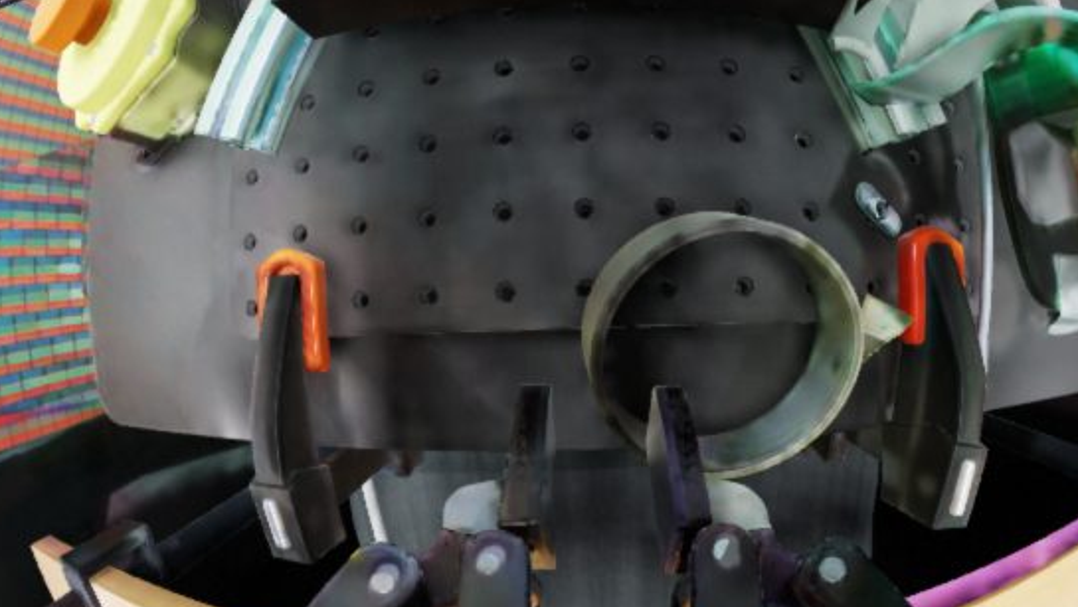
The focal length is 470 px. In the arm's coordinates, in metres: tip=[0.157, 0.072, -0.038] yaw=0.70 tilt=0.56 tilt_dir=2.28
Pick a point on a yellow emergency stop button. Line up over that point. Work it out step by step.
Yellow emergency stop button: at (167, 44)
Going straight down, the gripper lands at: (600, 396)
Error right in the picture ~ -0.167 m
Error up in the picture ~ 0.133 m
Picture right, in the arm's axes = (cos(yaw), sin(yaw)) = (cos(0.70), sin(0.70)) = (0.765, 0.644)
Picture up, in the arm's axes = (-sin(yaw), cos(yaw)) = (-0.644, 0.765)
Move = error right * picture right + error up * picture up = -0.167 * (0.765, 0.644) + 0.133 * (-0.644, 0.765) = (-0.213, -0.006) m
New position = tip + move = (0.157, 0.072) + (-0.213, -0.006) = (-0.056, 0.066) m
Distance to move = sqrt((-0.213)**2 + (-0.006)**2) = 0.213 m
Lined up before moving (within 0.02 m)? 0.213 >= 0.02, so no
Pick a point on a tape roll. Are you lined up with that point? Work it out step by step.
Tape roll: at (806, 410)
Going straight down, the gripper lands at: (600, 396)
Error right in the picture ~ 0.069 m
Error up in the picture ~ -0.010 m
Picture right, in the arm's axes = (cos(yaw), sin(yaw)) = (cos(0.70), sin(0.70)) = (0.765, 0.644)
Picture up, in the arm's axes = (-sin(yaw), cos(yaw)) = (-0.644, 0.765)
Move = error right * picture right + error up * picture up = 0.069 * (0.765, 0.644) + (-0.010) * (-0.644, 0.765) = (0.059, 0.037) m
New position = tip + move = (0.157, 0.072) + (0.059, 0.037) = (0.216, 0.109) m
Distance to move = sqrt(0.059**2 + 0.037**2) = 0.070 m
Lined up (within 0.02 m)? 0.070 >= 0.02, so no
